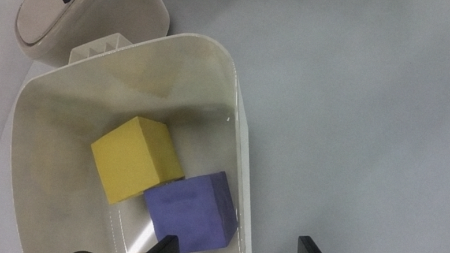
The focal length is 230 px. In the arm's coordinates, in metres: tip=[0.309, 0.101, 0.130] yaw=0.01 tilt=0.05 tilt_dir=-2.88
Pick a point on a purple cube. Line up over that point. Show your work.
Purple cube: at (196, 219)
Spot straight below the gripper: (248, 219)
Offset right in the image ≈ -0.039 m
Offset up in the image ≈ 0.006 m
Image right, in the arm's axes = (cos(yaw), sin(yaw)) = (cos(0.01), sin(0.01)) = (1.000, 0.010)
Image up, in the arm's axes = (-sin(yaw), cos(yaw)) = (-0.010, 1.000)
Move = offset right * image right + offset up * image up = -0.039 * (1.000, 0.010) + 0.006 * (-0.010, 1.000) = (-0.039, 0.006) m
New position = tip + move = (0.309, 0.101) + (-0.039, 0.006) = (0.270, 0.107) m
Distance to move = sqrt((-0.039)^2 + 0.006^2) = 0.039 m
Lined up to begin with (within 0.02 m)? 0.039 >= 0.02, so no
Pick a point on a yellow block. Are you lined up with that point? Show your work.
Yellow block: at (144, 159)
Spot straight below the gripper: (248, 219)
Offset right in the image ≈ -0.082 m
Offset up in the image ≈ 0.053 m
Image right, in the arm's axes = (cos(yaw), sin(yaw)) = (cos(0.01), sin(0.01)) = (1.000, 0.010)
Image up, in the arm's axes = (-sin(yaw), cos(yaw)) = (-0.010, 1.000)
Move = offset right * image right + offset up * image up = -0.082 * (1.000, 0.010) + 0.053 * (-0.010, 1.000) = (-0.083, 0.052) m
New position = tip + move = (0.309, 0.101) + (-0.083, 0.052) = (0.226, 0.153) m
Distance to move = sqrt((-0.083)^2 + 0.052^2) = 0.098 m
Lined up (within 0.02 m)? 0.098 >= 0.02, so no
